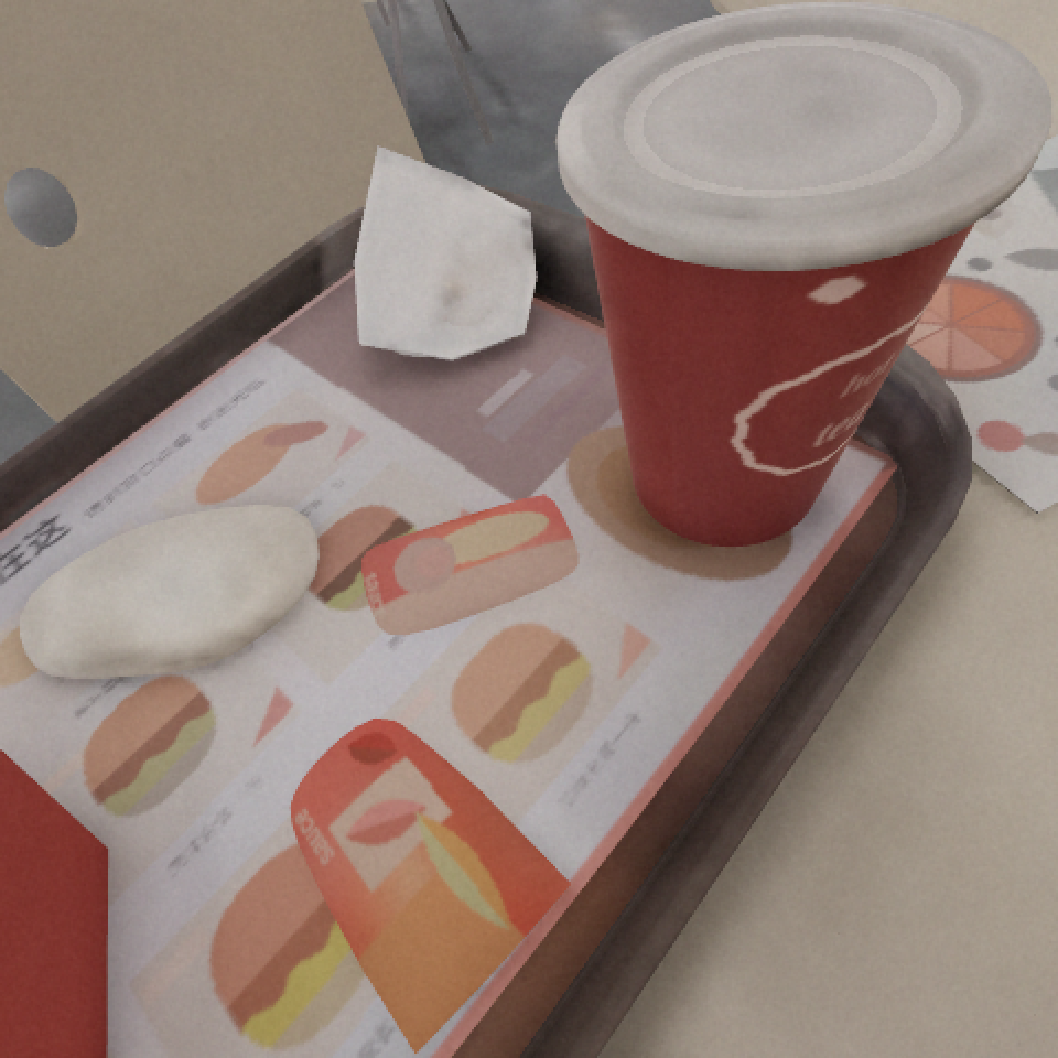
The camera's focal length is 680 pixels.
The distance between the camera and the white napkin comes out to 28.6cm.
The breadth of the white napkin is about 7.7cm.
